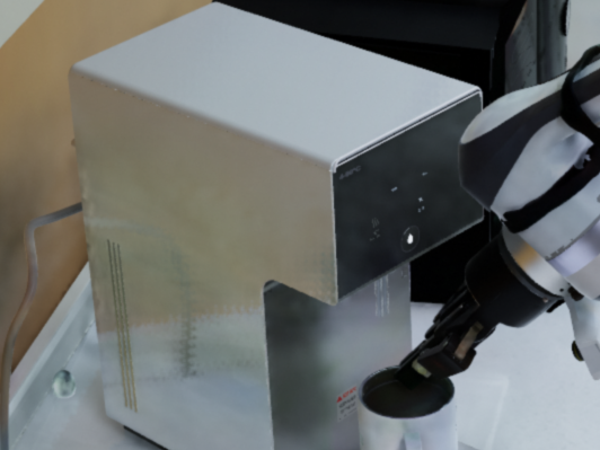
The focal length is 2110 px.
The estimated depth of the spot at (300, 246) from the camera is 1.69 m.
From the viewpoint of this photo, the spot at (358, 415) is 1.89 m away.
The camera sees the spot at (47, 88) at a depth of 2.10 m.
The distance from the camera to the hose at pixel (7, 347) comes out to 1.87 m.
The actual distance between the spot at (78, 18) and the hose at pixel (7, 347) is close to 0.44 m.
